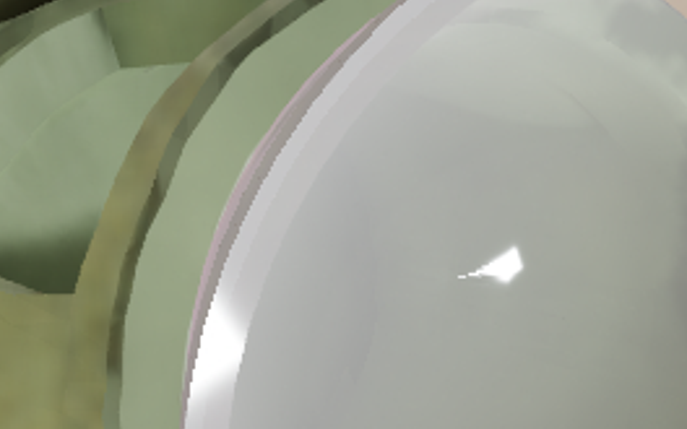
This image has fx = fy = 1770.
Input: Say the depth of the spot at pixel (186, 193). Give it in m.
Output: 0.132 m or so.
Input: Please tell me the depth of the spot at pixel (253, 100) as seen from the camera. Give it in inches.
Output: That's 5.3 in.
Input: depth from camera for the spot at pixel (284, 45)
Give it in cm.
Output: Roughly 13.6 cm.
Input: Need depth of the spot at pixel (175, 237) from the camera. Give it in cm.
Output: That's 13.2 cm.
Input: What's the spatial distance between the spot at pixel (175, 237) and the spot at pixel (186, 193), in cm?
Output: My estimate is 0.3 cm.
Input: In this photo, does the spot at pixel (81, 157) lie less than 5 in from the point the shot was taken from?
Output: No.
